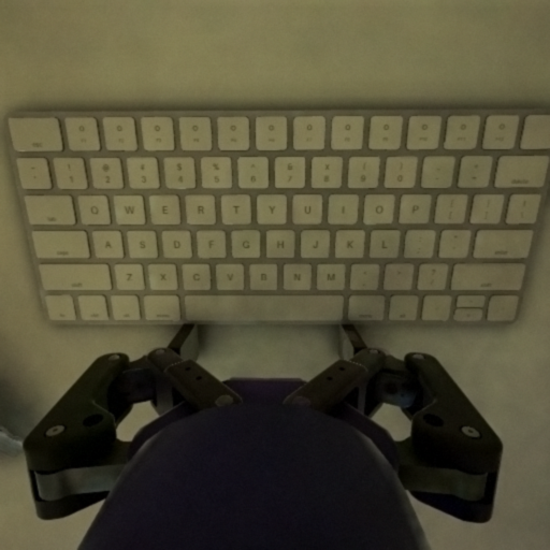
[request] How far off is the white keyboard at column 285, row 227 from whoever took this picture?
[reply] 171 mm or so.
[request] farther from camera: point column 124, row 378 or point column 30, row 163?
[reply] It would be point column 30, row 163.
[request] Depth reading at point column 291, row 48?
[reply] 158 mm or so.
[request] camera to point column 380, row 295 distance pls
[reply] It's about 180 mm away.
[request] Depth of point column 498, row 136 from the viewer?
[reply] Maybe 157 mm.
